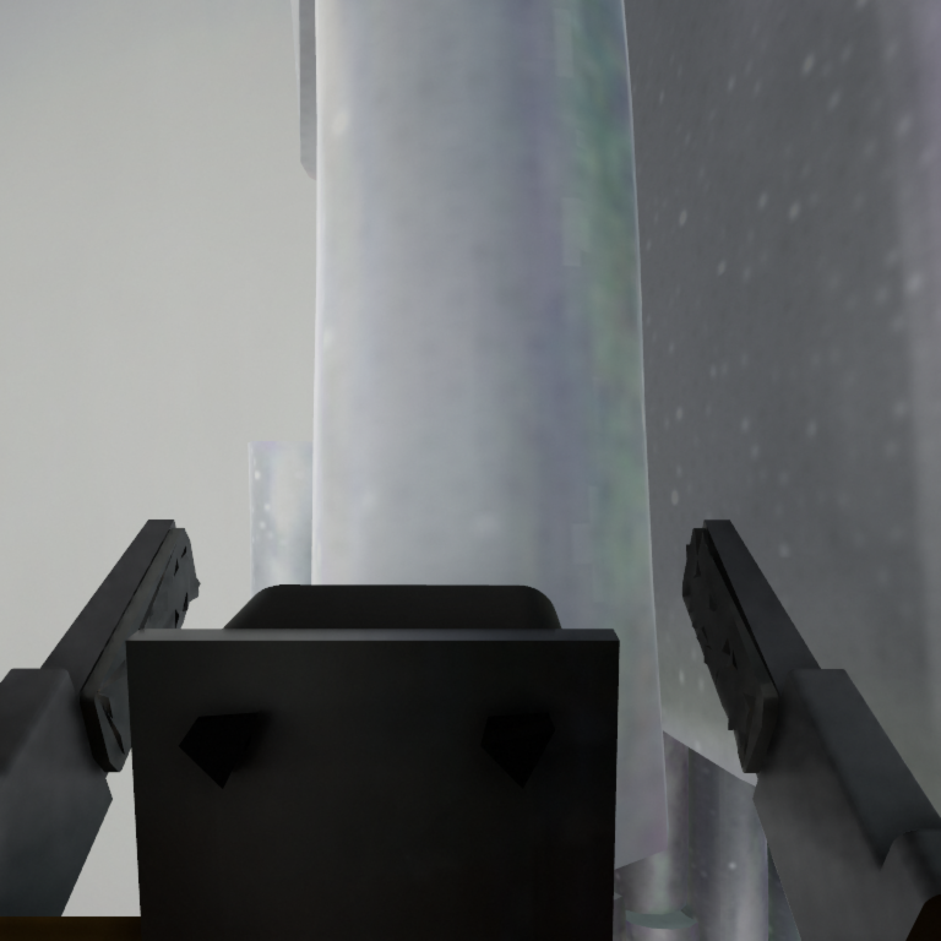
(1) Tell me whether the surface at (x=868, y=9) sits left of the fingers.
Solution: no
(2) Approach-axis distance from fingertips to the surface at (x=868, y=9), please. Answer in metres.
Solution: 0.040 m
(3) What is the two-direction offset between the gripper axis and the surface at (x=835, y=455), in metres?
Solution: right 0.067 m; up 0.017 m
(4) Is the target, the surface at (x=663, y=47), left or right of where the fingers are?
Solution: right
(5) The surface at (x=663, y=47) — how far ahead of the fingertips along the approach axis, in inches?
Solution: 4.9 in
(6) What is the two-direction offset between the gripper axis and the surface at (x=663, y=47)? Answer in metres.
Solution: right 0.056 m; up 0.071 m
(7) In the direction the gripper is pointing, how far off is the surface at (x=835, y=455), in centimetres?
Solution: 0.7 cm
